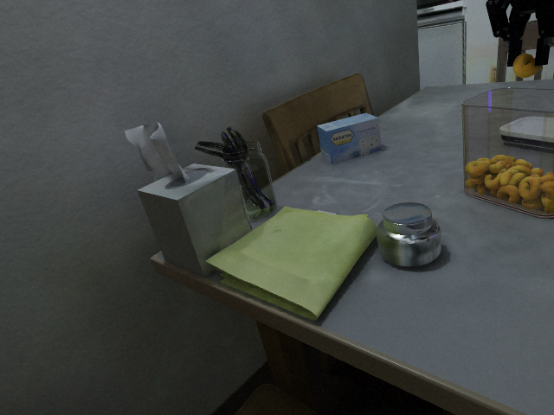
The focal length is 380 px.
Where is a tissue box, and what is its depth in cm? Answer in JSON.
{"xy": [200, 194], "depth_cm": 52.9}
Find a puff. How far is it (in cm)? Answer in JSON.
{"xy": [519, 70], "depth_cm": 56.9}
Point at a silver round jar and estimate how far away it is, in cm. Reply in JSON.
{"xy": [399, 252], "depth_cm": 47.8}
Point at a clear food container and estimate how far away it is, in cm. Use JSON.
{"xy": [507, 138], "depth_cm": 51.9}
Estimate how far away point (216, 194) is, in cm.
55.1
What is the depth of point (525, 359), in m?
0.34
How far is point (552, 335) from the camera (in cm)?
35.5
